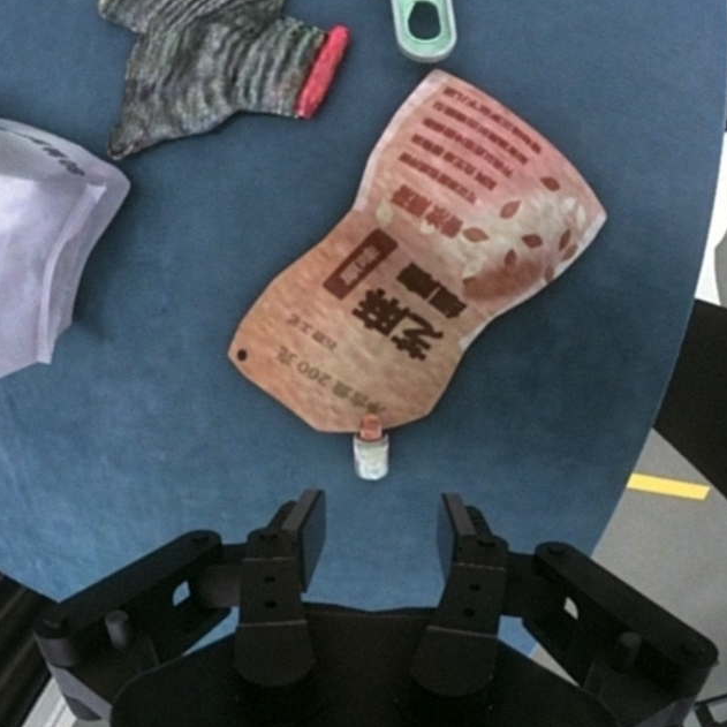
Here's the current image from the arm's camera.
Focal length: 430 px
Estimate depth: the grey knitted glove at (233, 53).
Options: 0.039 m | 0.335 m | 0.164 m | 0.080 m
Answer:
0.164 m
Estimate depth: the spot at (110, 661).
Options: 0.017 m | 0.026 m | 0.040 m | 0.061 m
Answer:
0.061 m
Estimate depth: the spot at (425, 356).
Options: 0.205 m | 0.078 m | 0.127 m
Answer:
0.205 m
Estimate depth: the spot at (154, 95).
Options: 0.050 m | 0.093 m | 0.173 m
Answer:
0.173 m
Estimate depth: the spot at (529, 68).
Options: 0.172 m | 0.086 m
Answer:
0.172 m
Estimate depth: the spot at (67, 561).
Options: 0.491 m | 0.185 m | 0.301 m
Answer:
0.301 m
